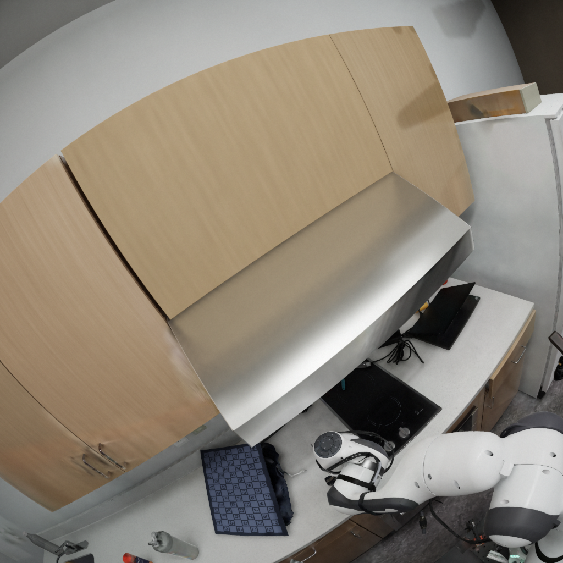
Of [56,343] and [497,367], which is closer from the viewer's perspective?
[56,343]

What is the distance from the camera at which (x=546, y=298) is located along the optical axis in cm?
96.1

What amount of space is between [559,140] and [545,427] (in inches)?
38.10

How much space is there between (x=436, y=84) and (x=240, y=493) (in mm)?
1728

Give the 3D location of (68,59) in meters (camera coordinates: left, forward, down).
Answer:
(0.729, 0.581, -0.761)

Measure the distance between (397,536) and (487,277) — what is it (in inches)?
60.77

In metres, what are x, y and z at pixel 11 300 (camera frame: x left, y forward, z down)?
(0.613, 0.451, 0.043)

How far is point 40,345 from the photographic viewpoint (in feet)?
1.646

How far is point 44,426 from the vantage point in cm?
52.9

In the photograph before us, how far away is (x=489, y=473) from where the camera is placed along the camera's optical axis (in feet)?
0.834

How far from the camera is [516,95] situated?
2.176ft

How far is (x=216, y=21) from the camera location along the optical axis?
750mm

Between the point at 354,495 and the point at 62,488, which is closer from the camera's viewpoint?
the point at 354,495

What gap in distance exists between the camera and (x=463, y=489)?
273 mm

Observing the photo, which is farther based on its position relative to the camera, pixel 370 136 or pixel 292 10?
pixel 292 10

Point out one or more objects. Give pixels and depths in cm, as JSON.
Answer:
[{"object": "blue checkered panel", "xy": [232, 487], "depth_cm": 93.3}, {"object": "box", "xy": [501, 102], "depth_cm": 73.9}, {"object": "light wood panel", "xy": [412, 139], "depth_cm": 79.6}, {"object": "dark blue cloth", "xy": [281, 484], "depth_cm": 88.4}]

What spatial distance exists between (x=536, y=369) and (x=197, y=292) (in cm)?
185.2

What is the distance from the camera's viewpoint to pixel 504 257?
110.4 cm
